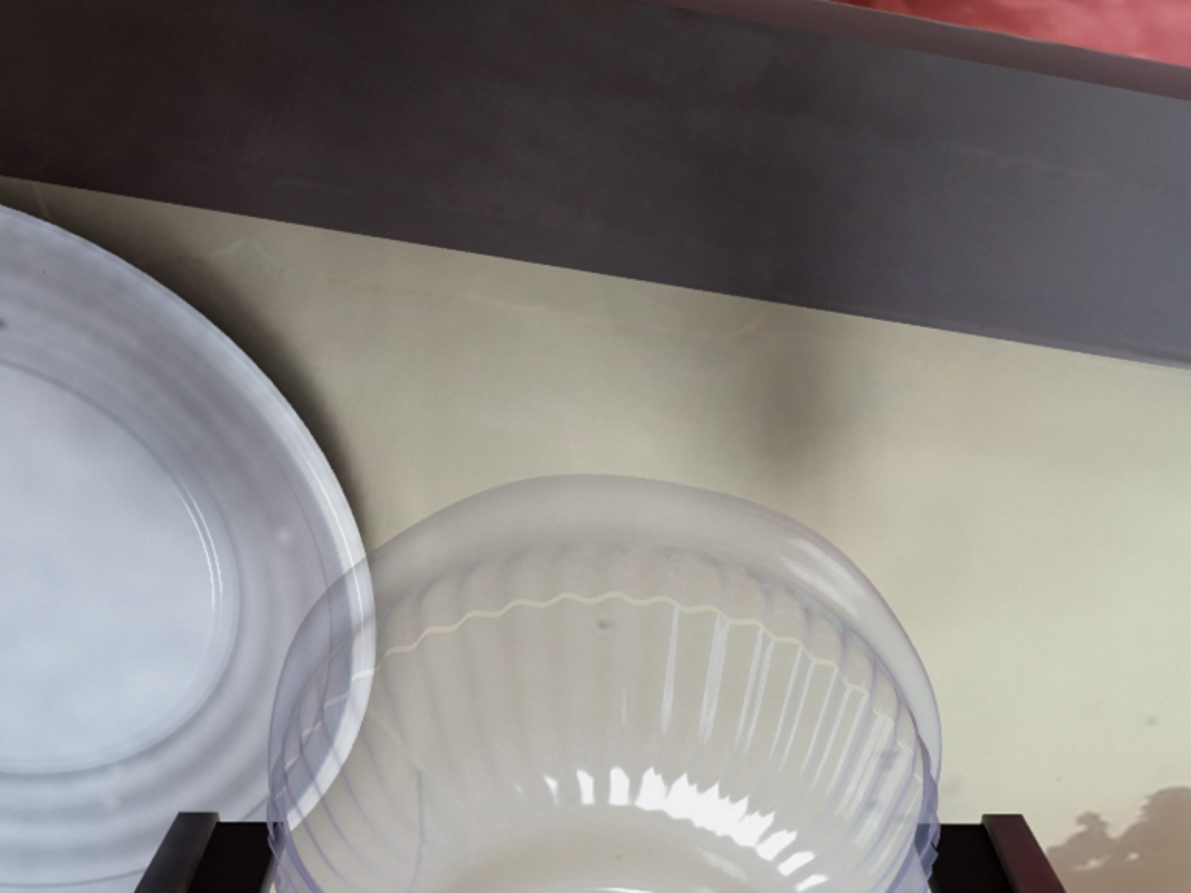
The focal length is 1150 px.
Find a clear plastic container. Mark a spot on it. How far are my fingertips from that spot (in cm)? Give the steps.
Where the fingertips would meet: pixel (599, 833), depth ≈ 14.1 cm
Clear plastic container: pixel (799, 805), depth ≈ 10.8 cm
Ahead = object depth - fingertip depth = 10.8 - 14.1 = -3.3 cm
Right of the fingertips ≈ 1.9 cm
Down from the fingertips ≈ -1.4 cm
Total distance = √(ahead² + right² + down²) = √((-3.3)² + 1.9² + (-1.4)²) = 4.1 cm
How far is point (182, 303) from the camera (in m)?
0.154
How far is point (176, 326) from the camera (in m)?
0.153
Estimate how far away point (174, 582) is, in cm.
18.4
